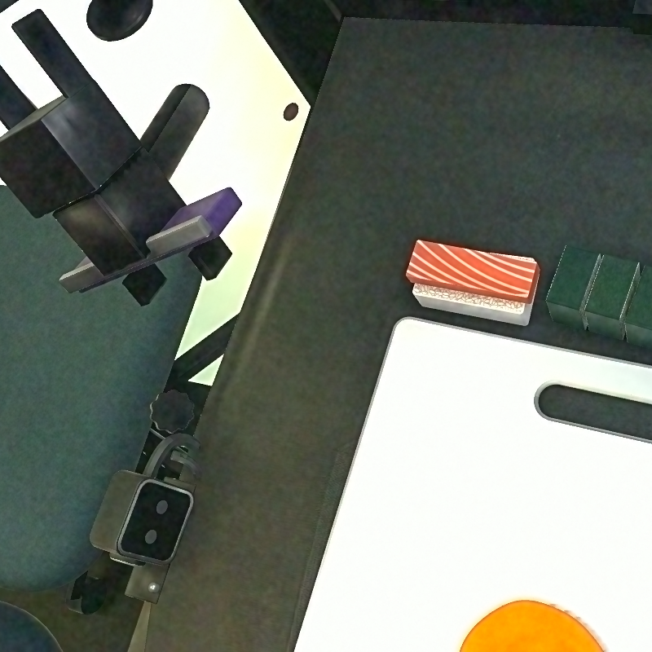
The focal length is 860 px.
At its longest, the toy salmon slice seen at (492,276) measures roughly 8 cm.
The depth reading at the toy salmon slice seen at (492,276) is 51 cm.
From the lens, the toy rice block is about 51 cm away.
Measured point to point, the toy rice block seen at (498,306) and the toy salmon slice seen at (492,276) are 2 cm apart.
